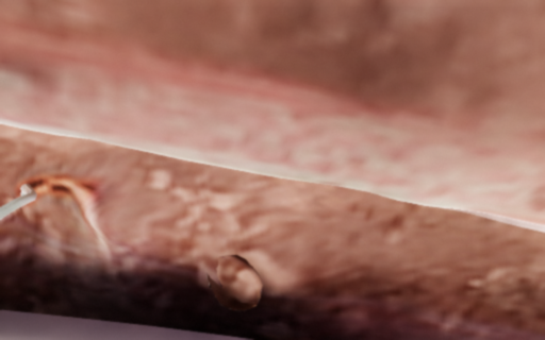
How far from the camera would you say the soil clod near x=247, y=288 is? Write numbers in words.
One hundred forty-three millimetres

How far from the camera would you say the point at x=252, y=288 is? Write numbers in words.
One hundred forty-three millimetres

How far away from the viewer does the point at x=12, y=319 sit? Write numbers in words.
One hundred twenty-four millimetres

